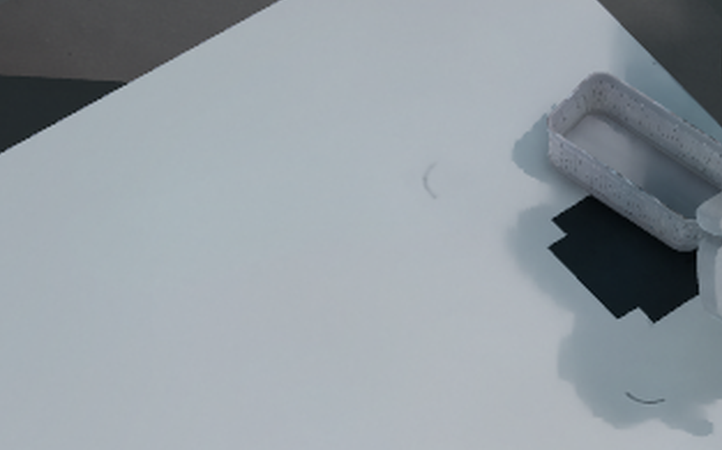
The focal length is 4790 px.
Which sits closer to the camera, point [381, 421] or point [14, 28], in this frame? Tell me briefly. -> Point [381, 421], by the look of it.
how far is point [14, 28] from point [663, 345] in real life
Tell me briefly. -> Best guess: 1.34 metres.
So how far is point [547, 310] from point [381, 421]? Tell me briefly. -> approx 0.20 metres
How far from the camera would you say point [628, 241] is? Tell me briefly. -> Somewhere near 4.46 metres.
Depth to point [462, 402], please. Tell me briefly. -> Roughly 4.34 metres from the viewpoint.
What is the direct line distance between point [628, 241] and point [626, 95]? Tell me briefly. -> Approximately 0.14 metres.
